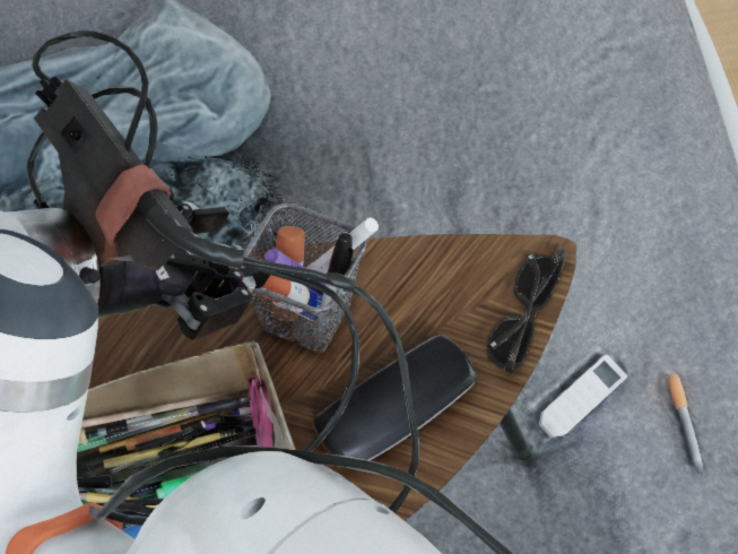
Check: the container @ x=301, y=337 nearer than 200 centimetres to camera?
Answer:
Yep.
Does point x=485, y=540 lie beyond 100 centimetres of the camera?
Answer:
Nope.
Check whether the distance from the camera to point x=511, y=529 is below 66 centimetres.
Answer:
Nope.
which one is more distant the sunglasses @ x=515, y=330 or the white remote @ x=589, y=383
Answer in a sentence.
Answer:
Between the white remote @ x=589, y=383 and the sunglasses @ x=515, y=330, the one that lies farther from the camera is the white remote.
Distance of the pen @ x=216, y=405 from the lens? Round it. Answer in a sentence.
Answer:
Along the camera's viewing axis, the pen @ x=216, y=405 is 103 centimetres out.
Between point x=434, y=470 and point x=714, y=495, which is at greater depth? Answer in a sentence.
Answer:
Out of point x=434, y=470 and point x=714, y=495, the one further from the camera is point x=714, y=495.
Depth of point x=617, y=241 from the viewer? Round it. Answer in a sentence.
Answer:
Relative to the camera, point x=617, y=241 sits at a depth of 171 centimetres.
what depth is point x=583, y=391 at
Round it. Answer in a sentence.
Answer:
The camera is separated from point x=583, y=391 by 158 centimetres.
